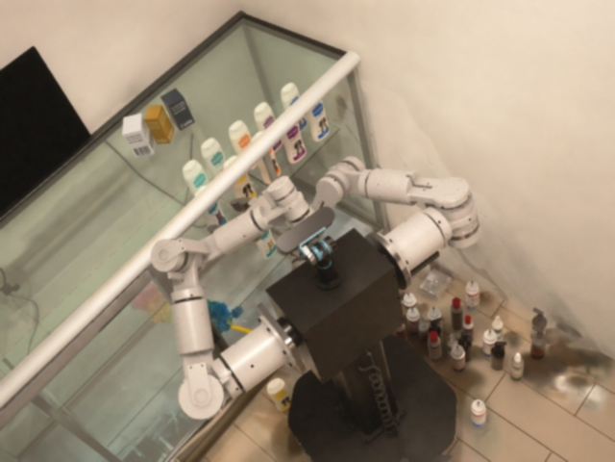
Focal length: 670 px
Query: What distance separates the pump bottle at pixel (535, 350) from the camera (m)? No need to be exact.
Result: 2.5 m
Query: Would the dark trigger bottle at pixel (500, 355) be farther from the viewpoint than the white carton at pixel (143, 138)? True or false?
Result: true
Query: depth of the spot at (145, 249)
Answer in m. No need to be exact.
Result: 1.9 m
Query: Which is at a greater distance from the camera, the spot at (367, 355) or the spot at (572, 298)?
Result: the spot at (572, 298)
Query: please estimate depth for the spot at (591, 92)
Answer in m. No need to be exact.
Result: 1.7 m
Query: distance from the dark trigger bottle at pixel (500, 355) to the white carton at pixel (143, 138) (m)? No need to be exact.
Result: 1.5 m
